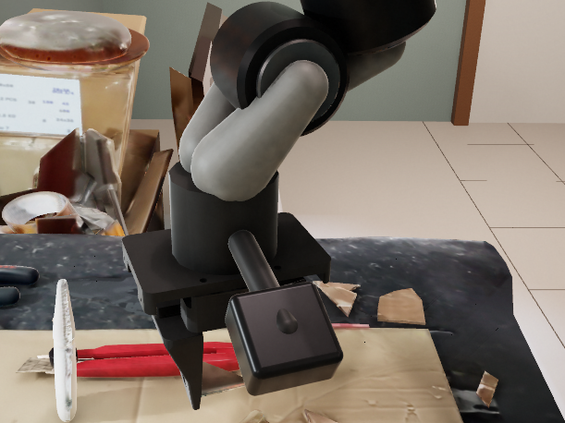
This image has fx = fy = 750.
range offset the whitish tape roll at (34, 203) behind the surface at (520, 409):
400 mm
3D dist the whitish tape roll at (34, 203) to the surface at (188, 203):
641 mm
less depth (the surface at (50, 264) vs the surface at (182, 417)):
The surface at (182, 417)
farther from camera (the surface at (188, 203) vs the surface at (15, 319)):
The surface at (15, 319)
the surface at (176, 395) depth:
549 mm
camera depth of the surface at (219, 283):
377 mm
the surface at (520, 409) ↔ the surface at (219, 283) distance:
291 mm
